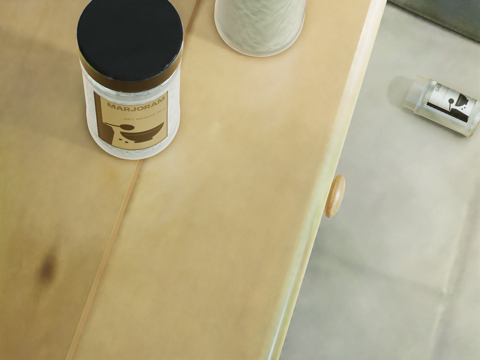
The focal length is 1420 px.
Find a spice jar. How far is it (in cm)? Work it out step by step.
Position in the image: (443, 112)
Edges: (436, 122), (452, 88)
Span in pixels = sqrt((452 - 436)^2 + (122 - 88)^2) = 38 px
Actual span ≈ 4.3 cm
Distance from the camera = focal length * actual span / span in pixels = 1420 * 4.3 / 38 = 160.7 cm
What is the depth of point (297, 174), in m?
0.67
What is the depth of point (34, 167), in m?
0.66
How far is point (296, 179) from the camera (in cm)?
66.5
